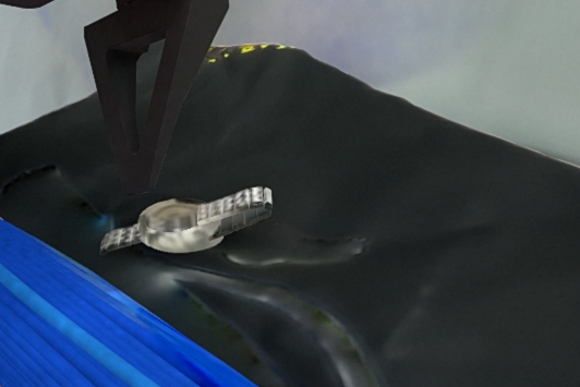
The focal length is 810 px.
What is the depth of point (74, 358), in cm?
24.3
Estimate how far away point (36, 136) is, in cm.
44.4
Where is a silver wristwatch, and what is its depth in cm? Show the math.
Pixel: (168, 234)
Edge pixels: (104, 236), (271, 212)
Apparent size = √((271 − 104)² + (236 − 212)²) = 169 px
True size ≈ 7.5 cm
Depth = focal length × true size / apparent size = 810 × 7.5 / 169 = 35.9 cm
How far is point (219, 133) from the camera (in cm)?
41.0
